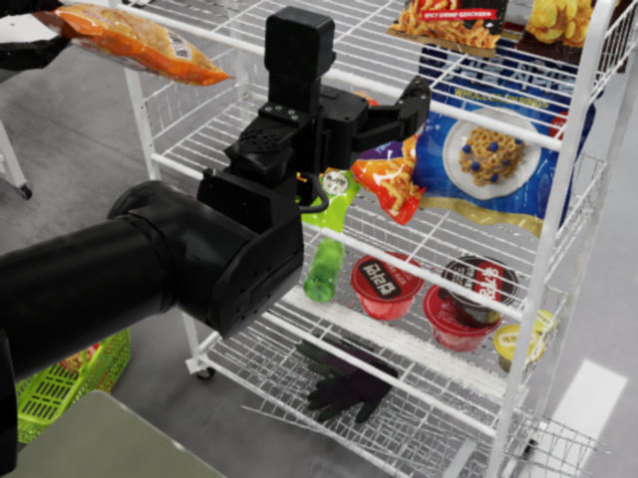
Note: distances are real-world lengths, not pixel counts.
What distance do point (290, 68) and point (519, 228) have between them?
153.7 centimetres

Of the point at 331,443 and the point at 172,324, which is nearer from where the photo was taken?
the point at 331,443

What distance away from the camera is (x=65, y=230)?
2.068m

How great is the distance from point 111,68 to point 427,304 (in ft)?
6.348

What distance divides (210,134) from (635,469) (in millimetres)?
1577

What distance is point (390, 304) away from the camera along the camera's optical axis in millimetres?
1244

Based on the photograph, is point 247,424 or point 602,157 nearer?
point 247,424

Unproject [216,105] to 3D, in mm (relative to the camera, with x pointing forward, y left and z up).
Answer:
(2516, 354, 464)

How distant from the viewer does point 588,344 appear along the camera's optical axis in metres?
1.695

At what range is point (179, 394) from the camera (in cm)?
164.0

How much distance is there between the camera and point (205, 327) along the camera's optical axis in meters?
1.783

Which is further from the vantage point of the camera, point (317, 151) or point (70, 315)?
point (317, 151)

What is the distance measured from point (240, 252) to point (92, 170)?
1910 mm

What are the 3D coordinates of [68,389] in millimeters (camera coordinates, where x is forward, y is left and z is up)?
(1664, 574, -346)

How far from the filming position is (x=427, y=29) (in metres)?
0.943

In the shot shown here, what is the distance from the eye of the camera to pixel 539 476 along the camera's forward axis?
57.43 inches

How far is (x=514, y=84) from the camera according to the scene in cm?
97.4
